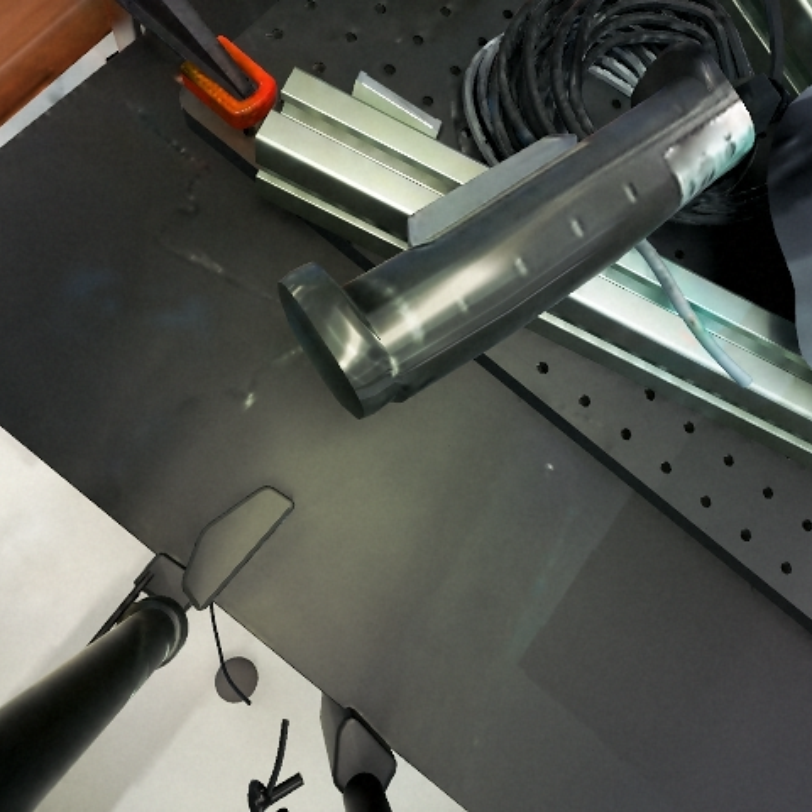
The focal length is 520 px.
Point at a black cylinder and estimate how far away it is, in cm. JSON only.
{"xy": [364, 356], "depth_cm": 15.7}
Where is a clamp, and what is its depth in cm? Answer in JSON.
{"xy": [200, 48], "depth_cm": 22.6}
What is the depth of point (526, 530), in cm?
24.8
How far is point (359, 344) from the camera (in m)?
0.157
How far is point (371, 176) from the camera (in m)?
0.206
